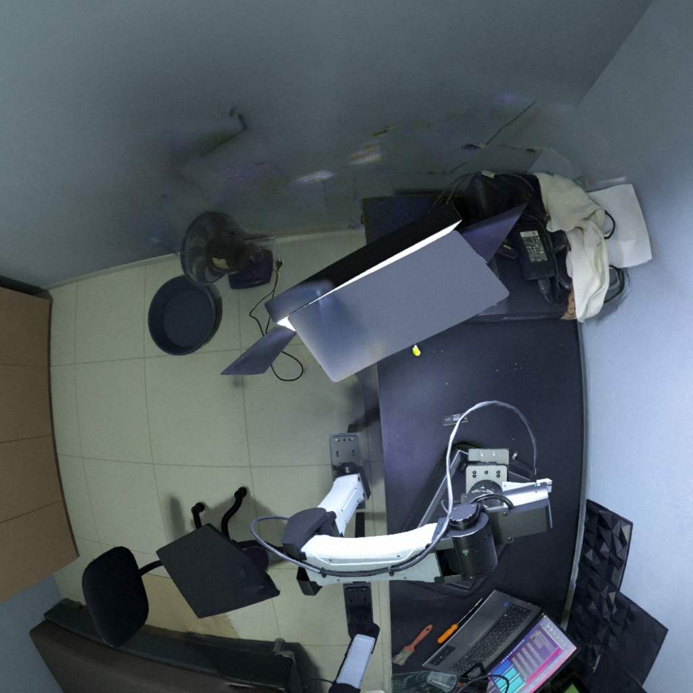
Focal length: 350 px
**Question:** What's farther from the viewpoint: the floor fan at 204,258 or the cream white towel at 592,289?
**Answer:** floor fan

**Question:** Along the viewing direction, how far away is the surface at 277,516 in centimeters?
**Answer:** 52.6

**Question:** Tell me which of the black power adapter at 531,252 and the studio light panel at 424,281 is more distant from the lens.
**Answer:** black power adapter

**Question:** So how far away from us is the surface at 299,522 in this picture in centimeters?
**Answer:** 47.1

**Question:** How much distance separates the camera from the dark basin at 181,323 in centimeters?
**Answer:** 171.5

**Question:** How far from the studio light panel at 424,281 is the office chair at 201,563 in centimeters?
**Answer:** 146.8

